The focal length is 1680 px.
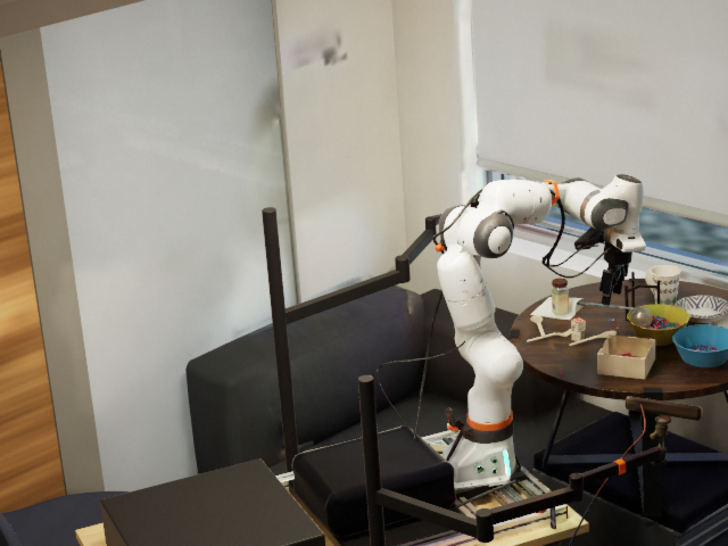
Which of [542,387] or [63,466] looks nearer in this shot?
[63,466]

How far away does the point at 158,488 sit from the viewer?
4.214m

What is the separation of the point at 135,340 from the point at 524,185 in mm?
1825

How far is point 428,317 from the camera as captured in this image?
6052 millimetres

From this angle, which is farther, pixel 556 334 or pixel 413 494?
pixel 556 334

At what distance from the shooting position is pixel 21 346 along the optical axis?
203.86 inches

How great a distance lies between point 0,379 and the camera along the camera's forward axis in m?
5.151

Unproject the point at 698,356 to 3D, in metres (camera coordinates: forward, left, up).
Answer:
(4.542, -0.906, -0.226)

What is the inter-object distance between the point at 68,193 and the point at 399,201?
60.70 inches

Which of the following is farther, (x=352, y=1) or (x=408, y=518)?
(x=352, y=1)

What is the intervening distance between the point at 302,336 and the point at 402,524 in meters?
1.607

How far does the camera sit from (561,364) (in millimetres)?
4658

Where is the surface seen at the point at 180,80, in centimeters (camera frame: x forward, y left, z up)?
(538.5, 58.9, 61.9)

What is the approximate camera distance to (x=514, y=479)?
4.305 metres

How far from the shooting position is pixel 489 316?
4.159 meters

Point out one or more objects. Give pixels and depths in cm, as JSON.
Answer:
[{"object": "wooden box", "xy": [644, 357], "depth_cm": 452.3}, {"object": "napkin", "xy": [540, 311], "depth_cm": 499.0}, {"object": "blue bowl", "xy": [711, 332], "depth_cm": 467.3}, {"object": "long metal ladle", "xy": [642, 314], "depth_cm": 476.0}]

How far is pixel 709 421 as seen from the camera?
558.7 cm

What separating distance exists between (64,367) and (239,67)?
1.143 meters
